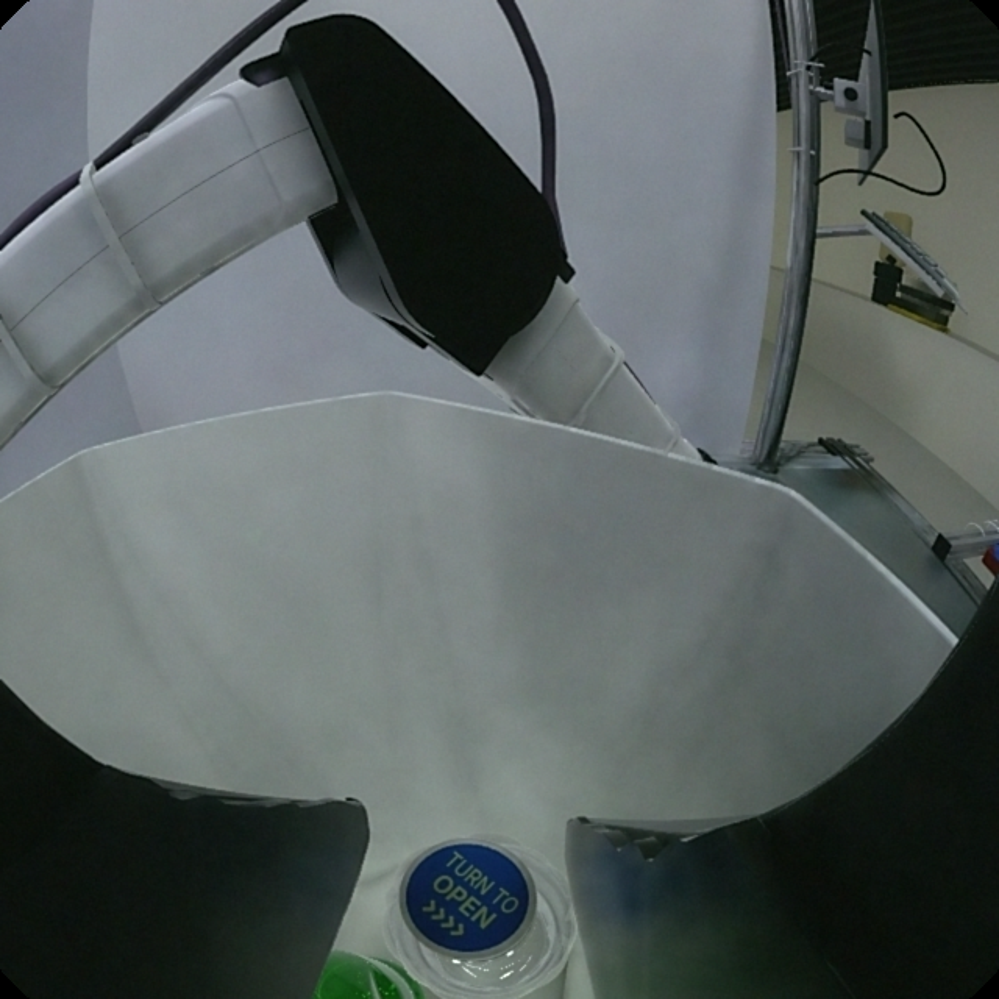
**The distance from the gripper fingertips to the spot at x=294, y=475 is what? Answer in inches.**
3.3

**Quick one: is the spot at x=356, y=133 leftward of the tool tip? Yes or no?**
Yes.

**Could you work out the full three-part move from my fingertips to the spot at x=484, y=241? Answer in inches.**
right by 0.2 / up by 5.5 / forward by 2.7

